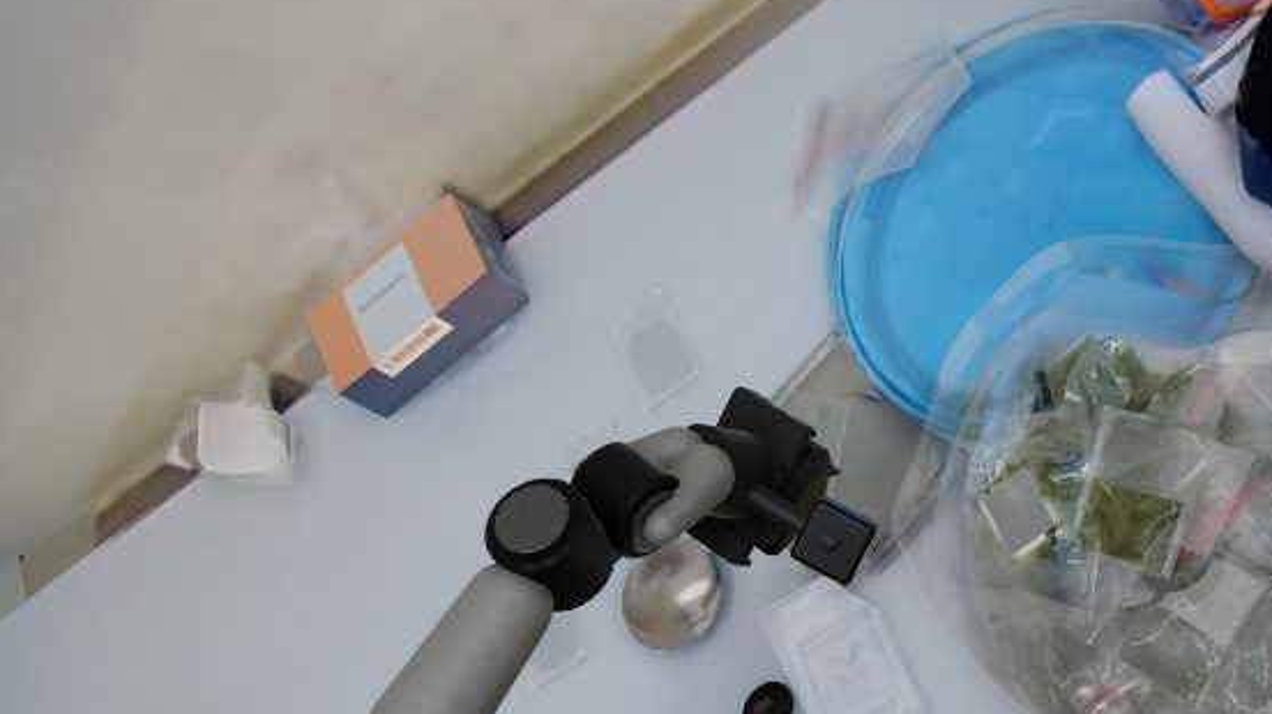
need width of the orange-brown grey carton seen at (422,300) About 0.12 m.
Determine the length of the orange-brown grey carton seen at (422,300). About 0.19 m.
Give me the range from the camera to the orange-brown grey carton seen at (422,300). About 1.71 m.
